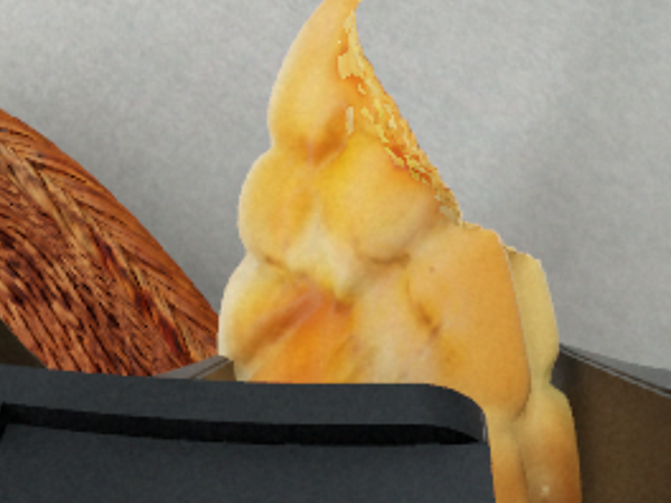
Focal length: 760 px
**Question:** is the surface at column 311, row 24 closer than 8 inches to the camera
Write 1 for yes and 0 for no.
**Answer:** 1

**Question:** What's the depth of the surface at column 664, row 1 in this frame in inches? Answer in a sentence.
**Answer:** The distance between the lens and the surface at column 664, row 1 is 10.7 inches.

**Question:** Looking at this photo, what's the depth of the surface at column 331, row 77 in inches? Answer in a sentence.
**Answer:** The photo places the surface at column 331, row 77 at a depth of 5.7 inches.

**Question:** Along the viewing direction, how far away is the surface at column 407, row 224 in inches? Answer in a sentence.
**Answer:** In this image, the depth of the surface at column 407, row 224 is roughly 5.4 inches.

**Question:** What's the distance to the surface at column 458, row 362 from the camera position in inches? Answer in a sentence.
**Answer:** The surface at column 458, row 362 has a depth from the camera of 5.3 inches.

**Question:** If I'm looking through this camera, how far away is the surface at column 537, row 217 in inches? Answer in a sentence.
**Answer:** The distance between the camera and the surface at column 537, row 217 comes out to 10.2 inches.

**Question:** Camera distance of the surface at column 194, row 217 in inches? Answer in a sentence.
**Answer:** Seen from the camera, the surface at column 194, row 217 lies at a depth of 10.2 inches.

